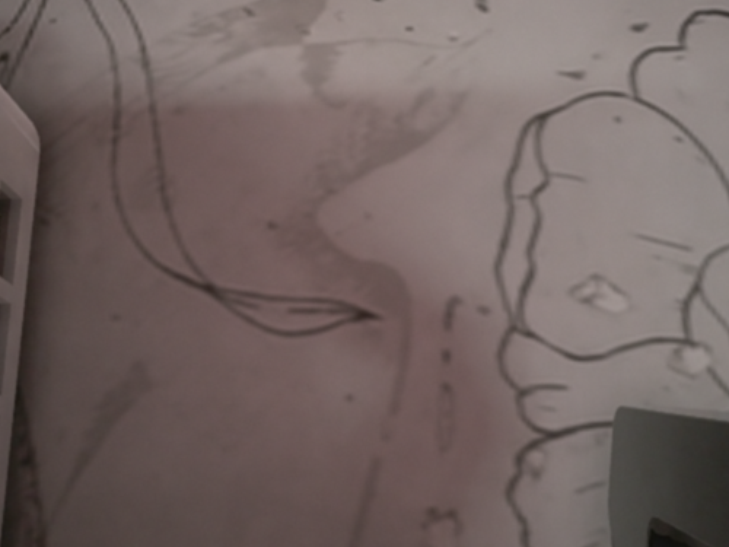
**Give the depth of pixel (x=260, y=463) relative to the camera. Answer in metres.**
~0.124 metres

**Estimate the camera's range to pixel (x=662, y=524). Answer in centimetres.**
~8.0 centimetres

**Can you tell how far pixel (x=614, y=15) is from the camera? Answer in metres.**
~0.139 metres

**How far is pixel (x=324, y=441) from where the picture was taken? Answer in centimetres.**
~12.4 centimetres

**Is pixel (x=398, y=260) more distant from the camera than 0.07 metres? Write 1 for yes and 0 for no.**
1

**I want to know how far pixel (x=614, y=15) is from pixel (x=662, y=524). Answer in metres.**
~0.083 metres

